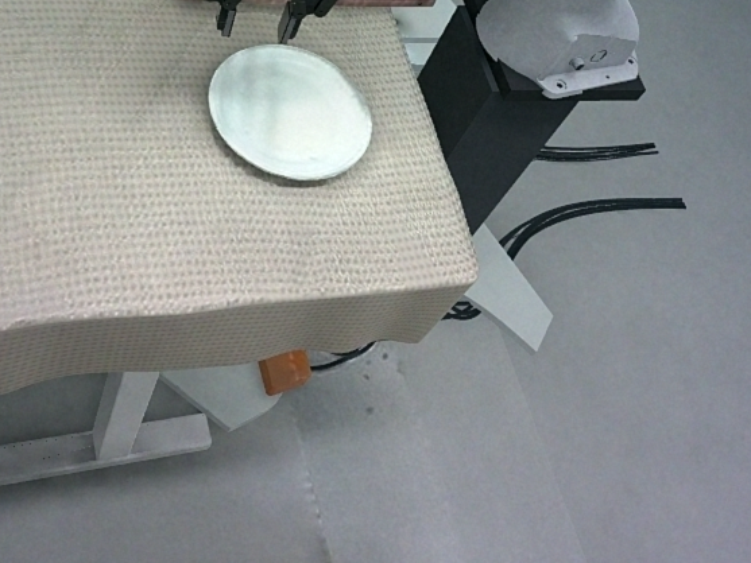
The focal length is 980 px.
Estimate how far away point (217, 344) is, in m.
0.993
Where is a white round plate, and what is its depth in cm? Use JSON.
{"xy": [258, 92], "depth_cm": 105.3}
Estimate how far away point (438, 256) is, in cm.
102.5
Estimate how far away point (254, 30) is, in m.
1.107
